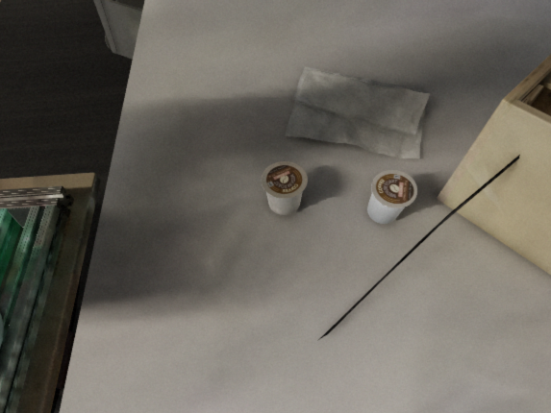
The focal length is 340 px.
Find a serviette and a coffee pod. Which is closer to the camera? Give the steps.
Serviette: pixel (398, 131), depth ≈ 45.5 cm
Coffee pod: pixel (386, 209), depth ≈ 35.9 cm
Depths: 35.9 < 45.5
Answer: coffee pod
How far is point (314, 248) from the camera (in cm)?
37.7
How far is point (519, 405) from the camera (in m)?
0.295
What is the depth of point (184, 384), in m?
0.313
